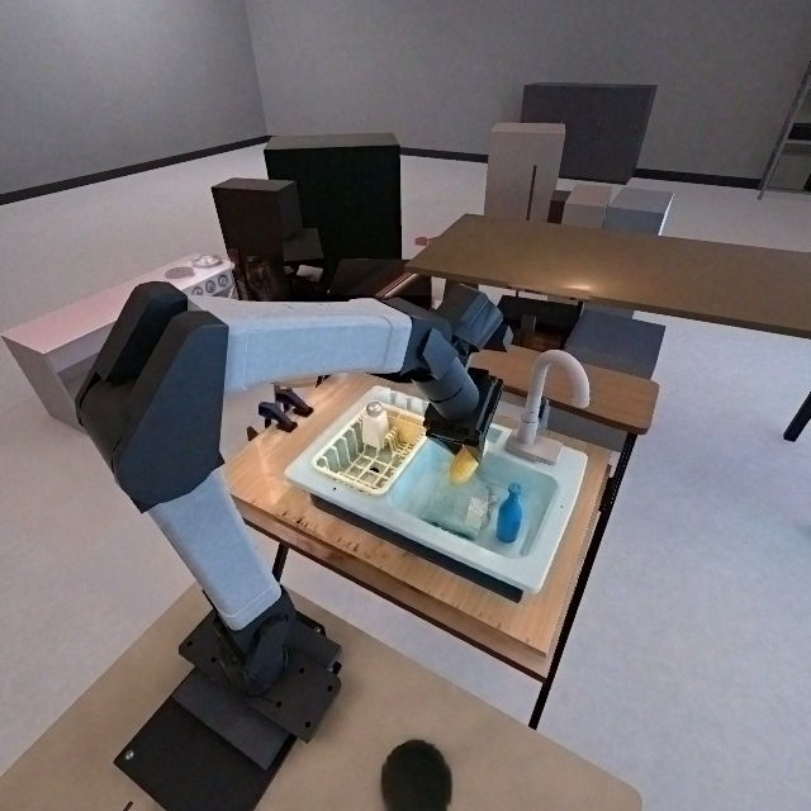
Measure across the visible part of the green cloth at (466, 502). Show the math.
Real size ≈ 8.7 cm
Endpoints: (435, 487), (486, 513)
Size in the image = √((486 − 435)² + (513 − 487)²) = 57 px
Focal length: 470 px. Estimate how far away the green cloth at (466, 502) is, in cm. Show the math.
Distance = focal length × real size / size in the image = 470 × 8.7 / 57 = 71.7 cm
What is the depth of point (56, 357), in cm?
183.3
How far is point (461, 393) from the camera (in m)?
0.546
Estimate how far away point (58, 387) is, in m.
1.887
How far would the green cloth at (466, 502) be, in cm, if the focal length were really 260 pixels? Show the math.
Distance = focal length × real size / size in the image = 260 × 8.7 / 57 = 39.7 cm
